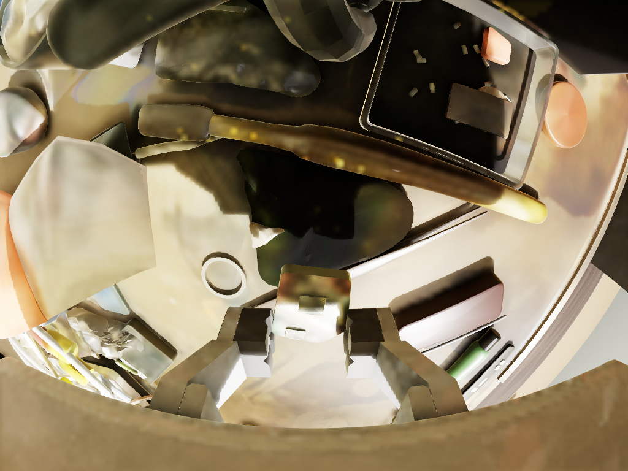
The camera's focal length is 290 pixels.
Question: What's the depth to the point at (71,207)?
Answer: Approximately 63 millimeters.

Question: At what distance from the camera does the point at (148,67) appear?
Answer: Approximately 102 millimeters.

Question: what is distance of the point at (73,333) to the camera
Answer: Approximately 160 millimeters.

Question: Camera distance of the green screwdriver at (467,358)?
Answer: Approximately 142 millimeters.

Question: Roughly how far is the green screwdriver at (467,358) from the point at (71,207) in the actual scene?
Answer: Approximately 196 millimeters.

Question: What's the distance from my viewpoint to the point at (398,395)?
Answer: Approximately 72 millimeters.

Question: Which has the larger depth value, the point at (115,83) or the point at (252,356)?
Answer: The point at (115,83).

